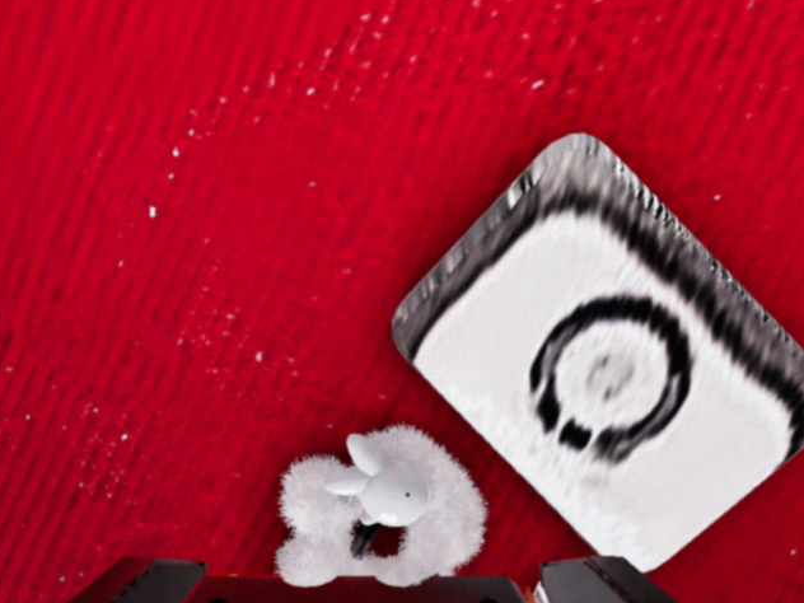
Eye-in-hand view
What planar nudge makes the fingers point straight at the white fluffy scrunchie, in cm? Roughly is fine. 2 cm to the right, 1 cm up
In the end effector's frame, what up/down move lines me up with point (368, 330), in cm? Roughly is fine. 6 cm up
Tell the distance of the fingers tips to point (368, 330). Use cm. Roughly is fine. 7 cm
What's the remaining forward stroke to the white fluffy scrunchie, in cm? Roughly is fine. 2 cm
